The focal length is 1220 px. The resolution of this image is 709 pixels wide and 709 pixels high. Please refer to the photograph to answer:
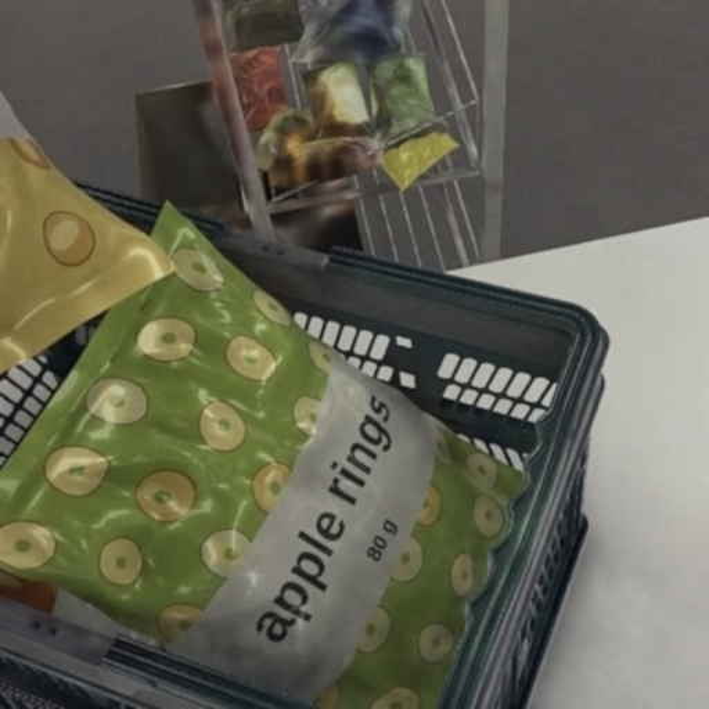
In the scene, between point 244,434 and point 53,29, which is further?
point 53,29

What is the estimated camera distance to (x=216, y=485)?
458mm

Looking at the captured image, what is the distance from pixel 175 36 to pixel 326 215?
766 millimetres

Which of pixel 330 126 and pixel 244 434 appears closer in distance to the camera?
pixel 244 434

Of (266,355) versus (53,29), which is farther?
(53,29)

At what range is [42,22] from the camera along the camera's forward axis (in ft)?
7.160

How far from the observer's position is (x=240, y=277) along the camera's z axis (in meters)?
0.501

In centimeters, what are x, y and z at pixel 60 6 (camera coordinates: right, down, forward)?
(-53.2, -62.9, 220.9)

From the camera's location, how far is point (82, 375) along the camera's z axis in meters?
0.465

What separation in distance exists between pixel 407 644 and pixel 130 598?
0.114 meters

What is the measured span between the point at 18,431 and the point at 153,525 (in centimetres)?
25.0

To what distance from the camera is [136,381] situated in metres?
0.467

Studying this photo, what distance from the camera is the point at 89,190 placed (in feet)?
1.831

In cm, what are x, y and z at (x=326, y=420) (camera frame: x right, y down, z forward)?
(-1.1, 2.6, 48.6)

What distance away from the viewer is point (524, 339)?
0.503 metres

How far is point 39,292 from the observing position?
364 mm

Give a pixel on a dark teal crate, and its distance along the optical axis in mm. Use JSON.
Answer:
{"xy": [496, 333], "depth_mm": 507}

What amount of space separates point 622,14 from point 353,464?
1740 millimetres
